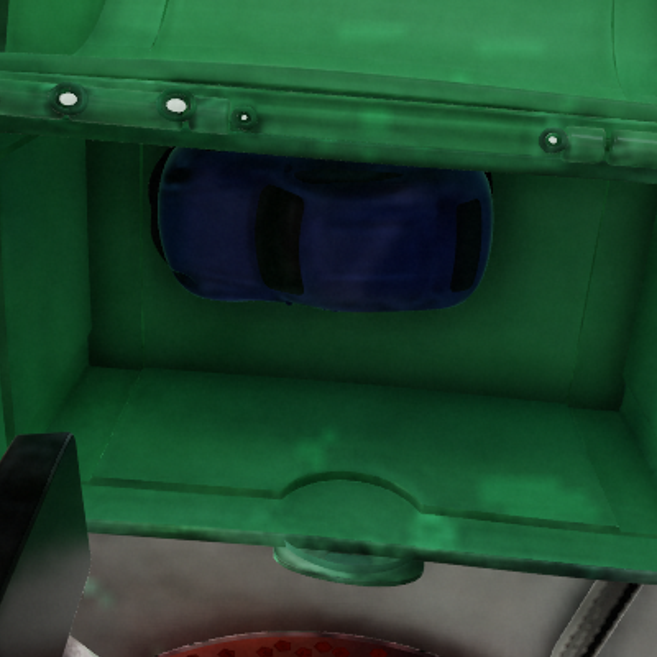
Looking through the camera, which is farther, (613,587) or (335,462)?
(613,587)

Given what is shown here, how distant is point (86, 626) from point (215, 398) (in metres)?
0.092

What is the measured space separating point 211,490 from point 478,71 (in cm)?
9.3

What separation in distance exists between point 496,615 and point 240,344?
105 millimetres

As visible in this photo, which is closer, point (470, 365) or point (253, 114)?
point (253, 114)

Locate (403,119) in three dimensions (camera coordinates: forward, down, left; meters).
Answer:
(0.165, -0.032, -0.011)

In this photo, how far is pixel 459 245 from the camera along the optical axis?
21.1 centimetres

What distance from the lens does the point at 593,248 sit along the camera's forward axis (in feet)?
0.761

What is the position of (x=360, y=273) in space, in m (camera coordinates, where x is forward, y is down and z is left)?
(0.210, -0.011, -0.006)

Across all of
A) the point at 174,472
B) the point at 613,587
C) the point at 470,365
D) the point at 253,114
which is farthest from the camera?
the point at 613,587

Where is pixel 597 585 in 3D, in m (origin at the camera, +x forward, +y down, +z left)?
(0.271, 0.065, -0.068)

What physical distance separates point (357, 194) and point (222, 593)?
128 millimetres

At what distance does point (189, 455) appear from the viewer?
0.709ft

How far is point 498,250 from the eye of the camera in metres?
0.233

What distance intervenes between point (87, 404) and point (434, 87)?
0.110m

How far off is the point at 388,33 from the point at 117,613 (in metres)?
0.171

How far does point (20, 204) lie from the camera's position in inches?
7.65

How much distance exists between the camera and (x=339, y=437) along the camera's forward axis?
22.7 cm

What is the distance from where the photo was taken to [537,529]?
0.683 feet

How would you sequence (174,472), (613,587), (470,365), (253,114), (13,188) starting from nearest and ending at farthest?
(253,114)
(13,188)
(174,472)
(470,365)
(613,587)

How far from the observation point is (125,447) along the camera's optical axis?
0.712 feet

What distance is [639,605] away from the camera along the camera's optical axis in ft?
0.922

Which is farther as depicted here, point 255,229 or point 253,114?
point 255,229
